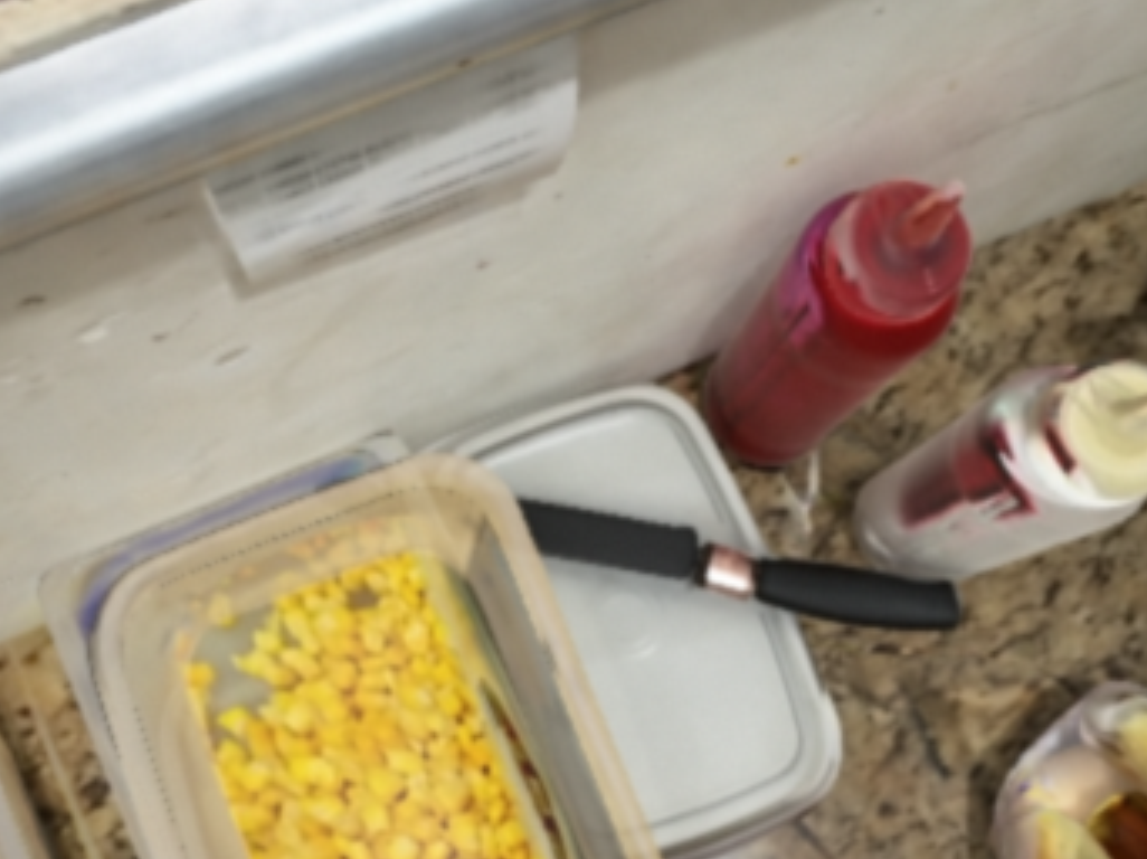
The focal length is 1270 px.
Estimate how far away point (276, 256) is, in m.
0.297
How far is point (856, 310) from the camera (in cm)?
44.4
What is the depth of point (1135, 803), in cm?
55.1
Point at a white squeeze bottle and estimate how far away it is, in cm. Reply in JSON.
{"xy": [970, 484], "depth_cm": 47.5}
